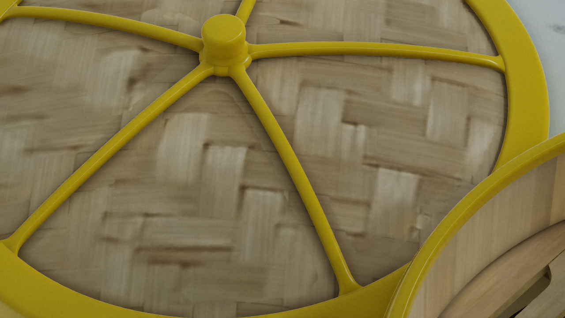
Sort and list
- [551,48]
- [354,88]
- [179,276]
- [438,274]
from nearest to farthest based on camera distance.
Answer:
1. [438,274]
2. [179,276]
3. [354,88]
4. [551,48]

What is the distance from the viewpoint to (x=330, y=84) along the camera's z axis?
0.520 metres

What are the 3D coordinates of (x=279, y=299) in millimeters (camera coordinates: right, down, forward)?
(-1, 43, 481)

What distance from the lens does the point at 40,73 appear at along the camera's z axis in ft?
1.771

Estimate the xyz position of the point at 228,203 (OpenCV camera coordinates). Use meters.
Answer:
(-0.017, 0.014, 0.494)

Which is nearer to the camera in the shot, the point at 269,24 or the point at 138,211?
the point at 138,211

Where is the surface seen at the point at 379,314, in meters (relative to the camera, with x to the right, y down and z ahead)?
(0.030, 0.047, 0.476)

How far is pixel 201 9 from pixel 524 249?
0.146 metres

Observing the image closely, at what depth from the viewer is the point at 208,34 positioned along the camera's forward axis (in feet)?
1.690

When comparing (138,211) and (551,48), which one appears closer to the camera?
(138,211)

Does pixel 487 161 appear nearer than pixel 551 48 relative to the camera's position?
Yes

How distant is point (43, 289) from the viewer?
0.488m

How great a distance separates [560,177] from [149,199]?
0.129 metres

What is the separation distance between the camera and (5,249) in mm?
499

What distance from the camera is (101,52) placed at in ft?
1.766

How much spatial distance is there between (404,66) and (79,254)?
5.02 inches

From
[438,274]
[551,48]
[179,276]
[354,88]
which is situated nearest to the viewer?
[438,274]

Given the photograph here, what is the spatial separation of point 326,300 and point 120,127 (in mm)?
91

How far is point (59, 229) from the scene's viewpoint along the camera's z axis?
49.9 centimetres

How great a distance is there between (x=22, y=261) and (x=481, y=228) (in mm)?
145

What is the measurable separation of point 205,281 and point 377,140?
0.074m

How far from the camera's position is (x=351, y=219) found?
19.40 inches

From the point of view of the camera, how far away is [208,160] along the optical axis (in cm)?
50.2
